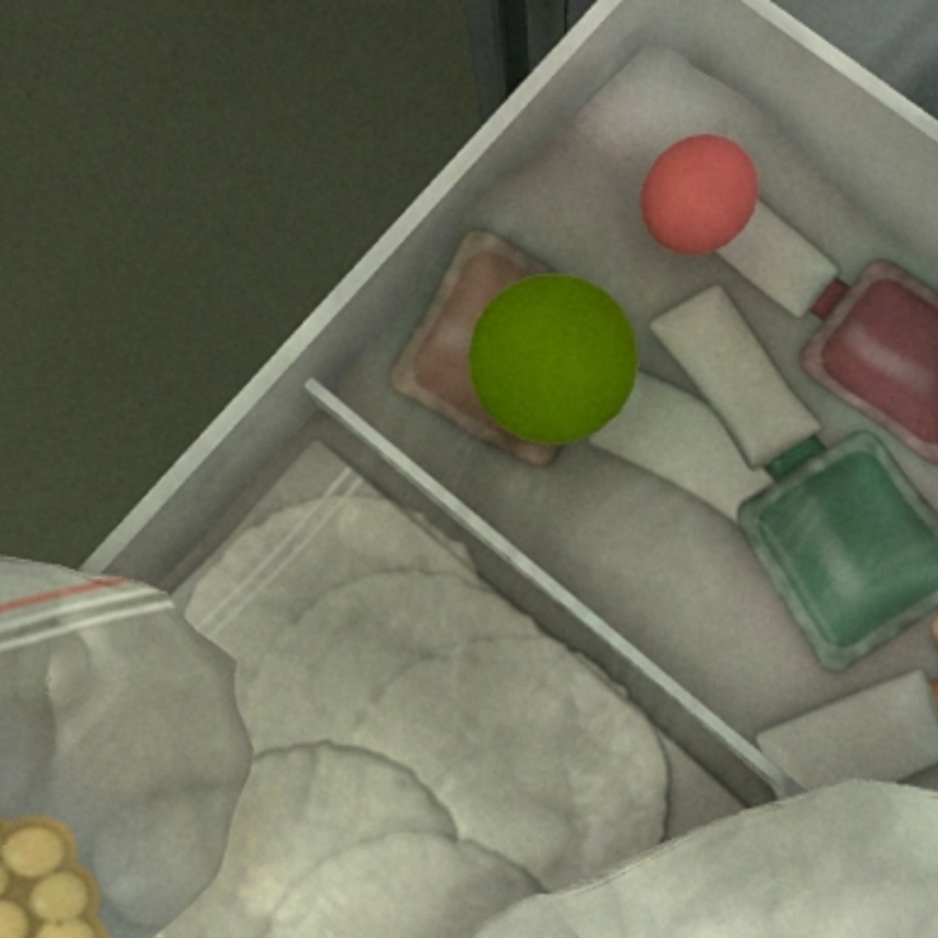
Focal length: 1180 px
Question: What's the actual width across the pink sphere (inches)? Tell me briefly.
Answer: The real width of the pink sphere is roughly 0.8 inches.

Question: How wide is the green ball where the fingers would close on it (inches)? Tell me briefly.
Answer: The span of the green ball from edge to edge is 1.0 inches.

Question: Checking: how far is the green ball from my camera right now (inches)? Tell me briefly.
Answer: From the lens, the green ball is about 6.5 inches away.

